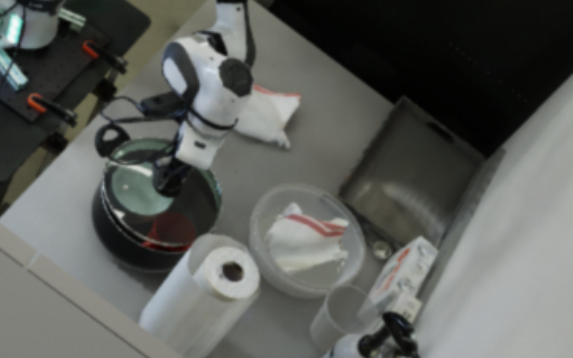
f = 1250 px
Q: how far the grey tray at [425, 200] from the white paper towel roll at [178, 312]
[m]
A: 0.87 metres or so.
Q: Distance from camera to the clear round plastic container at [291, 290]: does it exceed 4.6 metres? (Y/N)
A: N
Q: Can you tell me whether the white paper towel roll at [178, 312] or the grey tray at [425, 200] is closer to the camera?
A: That would be the white paper towel roll.
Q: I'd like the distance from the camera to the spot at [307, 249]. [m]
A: The spot at [307, 249] sits about 2.64 metres away.
